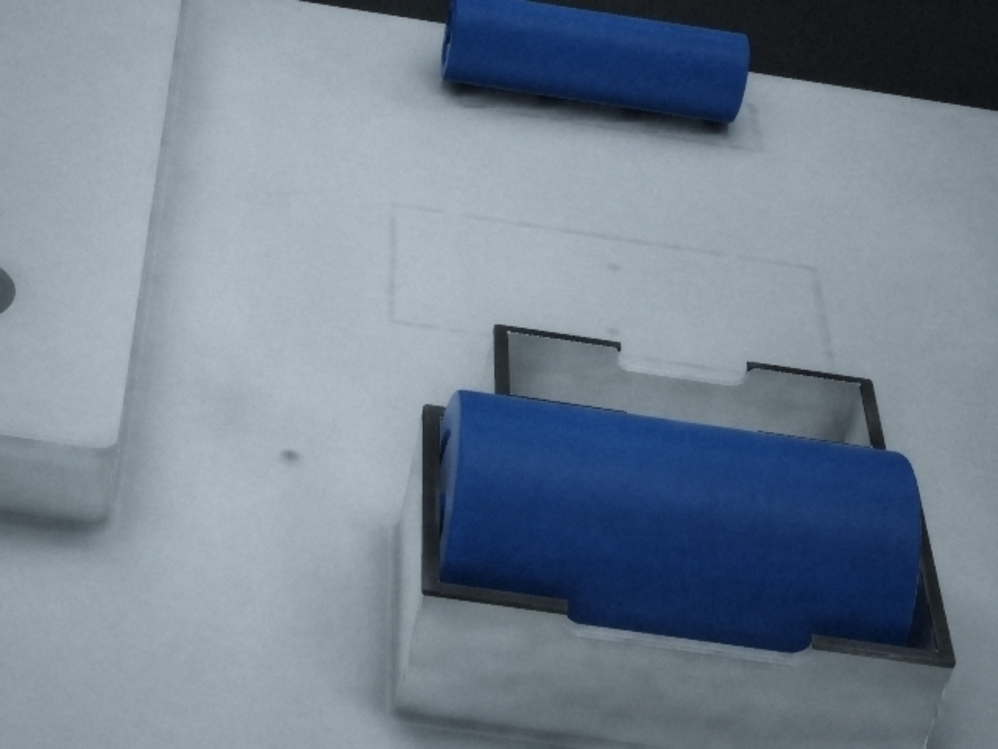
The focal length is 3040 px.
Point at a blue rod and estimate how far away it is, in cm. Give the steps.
Location: (702, 58)
Opposite edges: (444, 34), (746, 79)
Size in the image = sqrt((746 - 444)^2 + (79 - 34)^2) = 305 px
True size ≈ 5.1 cm
Distance = focal length * true size / size in the image = 3040 * 5.1 / 305 = 50.8 cm
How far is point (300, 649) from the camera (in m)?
0.382
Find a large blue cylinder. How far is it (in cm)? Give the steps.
Location: (638, 504)
Opposite edges: (439, 495), (919, 563)
Size in the image = sqrt((919 - 439)^2 + (563 - 495)^2) = 485 px
True size ≈ 5.9 cm
Distance = focal length * true size / size in the image = 3040 * 5.9 / 485 = 37.0 cm
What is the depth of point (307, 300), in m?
0.446
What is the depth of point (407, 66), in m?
0.509
